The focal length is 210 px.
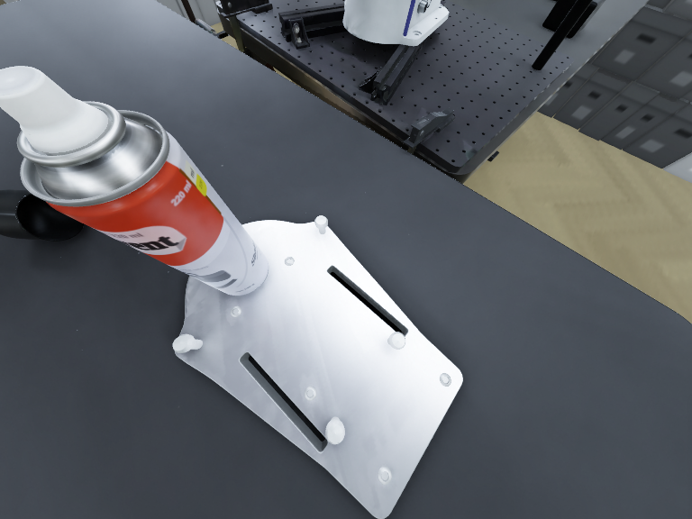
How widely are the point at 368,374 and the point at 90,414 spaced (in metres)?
0.244

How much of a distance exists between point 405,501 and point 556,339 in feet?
0.707

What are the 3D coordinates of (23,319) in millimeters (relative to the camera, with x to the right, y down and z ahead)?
(-320, 60, 208)

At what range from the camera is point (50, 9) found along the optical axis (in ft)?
1.444

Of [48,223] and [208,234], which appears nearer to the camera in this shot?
[208,234]

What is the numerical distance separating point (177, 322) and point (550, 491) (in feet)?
1.212

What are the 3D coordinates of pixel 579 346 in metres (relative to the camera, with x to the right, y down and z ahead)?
(0.248, 0.092, 0.222)

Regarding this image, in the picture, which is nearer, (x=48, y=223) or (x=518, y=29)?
(x=48, y=223)

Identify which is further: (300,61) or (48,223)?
(300,61)

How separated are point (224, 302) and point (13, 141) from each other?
0.419 meters

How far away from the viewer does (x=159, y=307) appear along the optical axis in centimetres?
21.8

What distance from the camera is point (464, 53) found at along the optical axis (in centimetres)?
43.8

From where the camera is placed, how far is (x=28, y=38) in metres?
0.396

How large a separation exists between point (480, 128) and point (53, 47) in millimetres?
789

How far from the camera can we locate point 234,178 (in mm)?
288

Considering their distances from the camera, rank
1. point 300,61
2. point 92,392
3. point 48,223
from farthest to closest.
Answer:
1. point 300,61
2. point 48,223
3. point 92,392

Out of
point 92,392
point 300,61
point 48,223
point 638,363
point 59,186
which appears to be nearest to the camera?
point 59,186

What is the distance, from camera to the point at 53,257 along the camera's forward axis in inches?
9.20

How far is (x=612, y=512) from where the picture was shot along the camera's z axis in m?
0.172

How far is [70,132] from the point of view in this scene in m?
0.069

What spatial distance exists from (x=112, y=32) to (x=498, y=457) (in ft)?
2.938

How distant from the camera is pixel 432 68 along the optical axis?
0.410 meters

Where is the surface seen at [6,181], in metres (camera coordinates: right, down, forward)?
(-0.438, -0.101, 0.270)
